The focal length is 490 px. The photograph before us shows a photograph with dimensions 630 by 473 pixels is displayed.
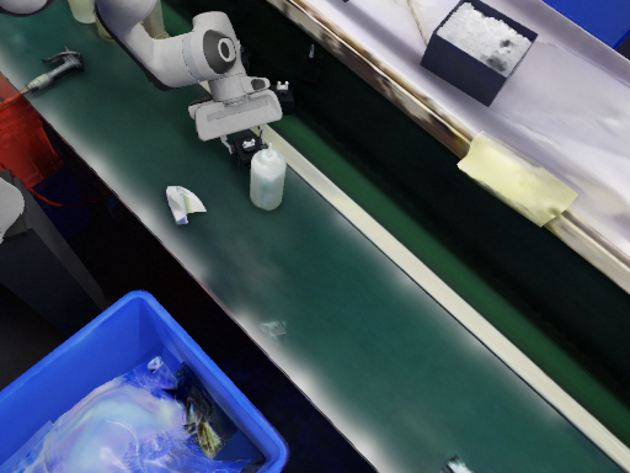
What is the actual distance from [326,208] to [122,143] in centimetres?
52.2

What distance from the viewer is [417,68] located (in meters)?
0.856

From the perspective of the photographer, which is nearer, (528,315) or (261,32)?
(528,315)

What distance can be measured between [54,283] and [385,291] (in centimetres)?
88.4

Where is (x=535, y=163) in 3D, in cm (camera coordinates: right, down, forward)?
(35.5, -11.8, 78.2)

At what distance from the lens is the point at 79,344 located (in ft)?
3.325

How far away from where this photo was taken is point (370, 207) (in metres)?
1.192

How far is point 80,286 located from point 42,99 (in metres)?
0.513

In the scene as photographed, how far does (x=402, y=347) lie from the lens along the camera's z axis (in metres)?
1.047

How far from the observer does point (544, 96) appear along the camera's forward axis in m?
0.866

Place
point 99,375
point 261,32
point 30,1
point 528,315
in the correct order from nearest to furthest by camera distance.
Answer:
1. point 30,1
2. point 528,315
3. point 99,375
4. point 261,32

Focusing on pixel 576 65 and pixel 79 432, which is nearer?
pixel 576 65

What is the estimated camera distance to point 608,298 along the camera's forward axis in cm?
116.5

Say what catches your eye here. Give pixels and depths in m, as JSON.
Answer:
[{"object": "air blow gun", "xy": [71, 62], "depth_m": 1.250}, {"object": "dark open box", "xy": [485, 91], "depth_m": 0.815}, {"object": "white squeeze bottle", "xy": [263, 177], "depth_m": 1.025}, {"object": "white filling", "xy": [498, 49], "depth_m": 0.806}]

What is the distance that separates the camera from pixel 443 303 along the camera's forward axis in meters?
1.097

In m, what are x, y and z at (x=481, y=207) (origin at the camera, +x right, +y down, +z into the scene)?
(0.423, -0.073, 1.235)

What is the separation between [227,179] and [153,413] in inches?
22.51

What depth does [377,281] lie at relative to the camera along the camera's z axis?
110.9cm
